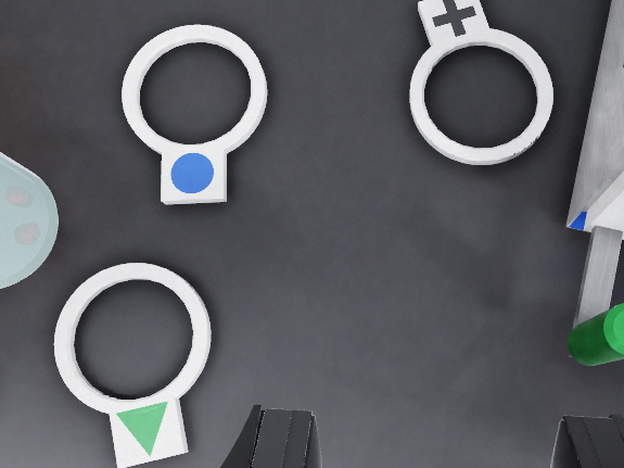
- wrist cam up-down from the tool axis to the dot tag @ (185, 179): 0.009 meters up.
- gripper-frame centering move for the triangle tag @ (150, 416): 0.105 meters to the left / 0.067 meters down.
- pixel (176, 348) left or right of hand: Left.
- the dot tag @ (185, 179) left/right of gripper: Left.
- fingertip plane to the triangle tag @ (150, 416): 0.092 meters.
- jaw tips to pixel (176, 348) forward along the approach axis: 0.114 meters.
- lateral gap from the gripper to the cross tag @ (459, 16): 0.018 meters to the right.
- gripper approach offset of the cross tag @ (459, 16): 0.198 meters.
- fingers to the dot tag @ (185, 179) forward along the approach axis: 0.152 meters.
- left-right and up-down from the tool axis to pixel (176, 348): 0.099 meters to the left / 0.049 meters down.
